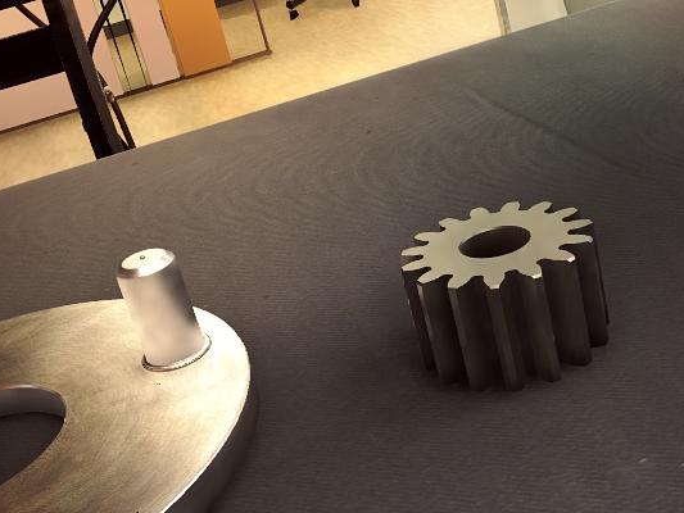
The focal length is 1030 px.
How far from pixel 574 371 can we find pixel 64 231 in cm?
22.9

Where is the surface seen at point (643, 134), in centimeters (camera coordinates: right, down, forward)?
(9.7, -3.9, 32.9)

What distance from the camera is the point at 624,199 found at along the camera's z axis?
0.940 feet

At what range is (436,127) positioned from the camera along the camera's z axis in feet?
1.27

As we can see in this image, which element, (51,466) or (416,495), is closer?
(416,495)

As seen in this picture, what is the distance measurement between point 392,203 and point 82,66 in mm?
455

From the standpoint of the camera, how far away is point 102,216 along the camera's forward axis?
1.277 feet

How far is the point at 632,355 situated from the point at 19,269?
0.734ft

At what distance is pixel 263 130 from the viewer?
44.3 cm

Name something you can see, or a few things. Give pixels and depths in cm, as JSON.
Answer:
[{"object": "metal gear", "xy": [516, 277], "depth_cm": 20.8}]

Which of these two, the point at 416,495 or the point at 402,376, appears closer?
the point at 416,495

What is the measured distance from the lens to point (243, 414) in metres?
0.22

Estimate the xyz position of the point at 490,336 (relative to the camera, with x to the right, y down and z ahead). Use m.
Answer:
(0.031, 0.017, 0.214)

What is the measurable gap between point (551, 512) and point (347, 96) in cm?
30.8

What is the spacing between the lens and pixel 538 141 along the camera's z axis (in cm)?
34.6

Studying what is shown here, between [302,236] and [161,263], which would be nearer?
[161,263]

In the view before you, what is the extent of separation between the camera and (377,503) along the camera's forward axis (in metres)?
0.19

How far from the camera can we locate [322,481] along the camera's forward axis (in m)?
0.20
